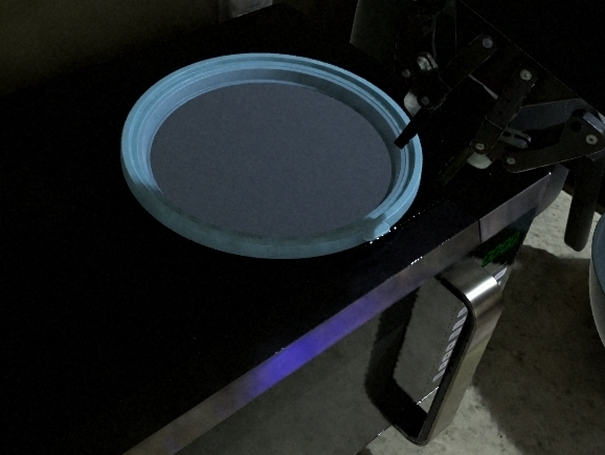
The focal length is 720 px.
In the depth comparison of the spot at pixel <205, 45> and the spot at pixel <334, 351>, the closer one is the spot at pixel <334, 351>.
The round disc at <183, 158> has a depth from the camera of 53.1 centimetres.
The distance of the spot at pixel <205, 45> from the round disc at <183, 158> is about 16.0 centimetres.
